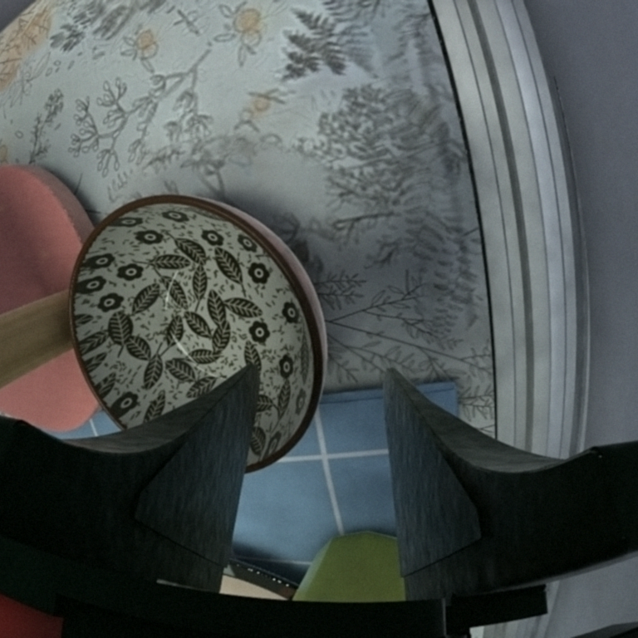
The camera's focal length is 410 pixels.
With respect to the gripper tips, the lateral displacement of point <596, 355> is 5.7 inches to the right.
Measured left/right from the fingertips, point <570, 154> sits 4.8 inches to the right.
The lateral shift required before the jaws line up with point <312, 268> is 0.2 inches to the left.
